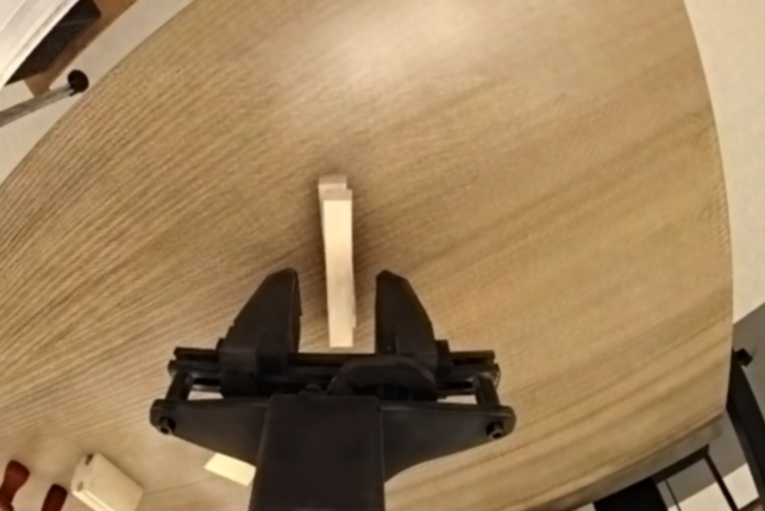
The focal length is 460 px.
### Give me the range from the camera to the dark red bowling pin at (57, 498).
30.4 cm.

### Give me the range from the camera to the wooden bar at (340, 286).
18.0 cm.

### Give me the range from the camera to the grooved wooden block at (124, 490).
28.2 cm.

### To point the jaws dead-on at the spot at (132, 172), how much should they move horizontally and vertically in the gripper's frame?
Left: 8.9 cm, up: 3.8 cm.

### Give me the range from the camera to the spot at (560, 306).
21.2 cm.

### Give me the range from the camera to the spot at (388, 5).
15.1 cm.

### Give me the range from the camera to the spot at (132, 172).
18.0 cm.

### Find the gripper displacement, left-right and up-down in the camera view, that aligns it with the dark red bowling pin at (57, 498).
Left: 26.5 cm, down: 25.7 cm.

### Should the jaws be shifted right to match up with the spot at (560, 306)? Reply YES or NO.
YES.

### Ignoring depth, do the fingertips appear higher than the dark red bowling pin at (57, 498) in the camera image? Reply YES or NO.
YES.

